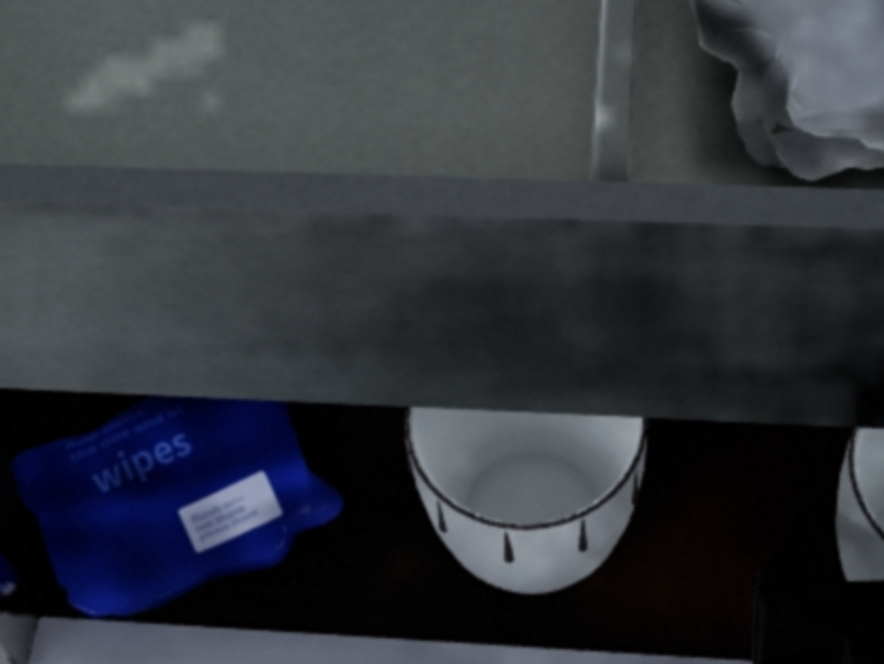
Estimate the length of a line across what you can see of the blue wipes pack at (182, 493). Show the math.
Real span ≈ 9.8 cm
Edge pixels: (48, 551), (298, 444)
Span in pixels = √((298 − 48)² + (551 − 444)²) = 272 px
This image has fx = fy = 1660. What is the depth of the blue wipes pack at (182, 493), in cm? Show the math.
Depth = focal length × real span / span in pixels = 1660 × 9.8 / 272 = 59.8 cm
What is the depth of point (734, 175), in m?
0.41
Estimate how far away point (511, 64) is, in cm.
43.0
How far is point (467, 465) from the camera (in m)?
0.61
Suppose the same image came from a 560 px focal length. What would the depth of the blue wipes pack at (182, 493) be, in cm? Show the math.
Depth = focal length × real span / span in pixels = 560 × 9.8 / 272 = 20.2 cm
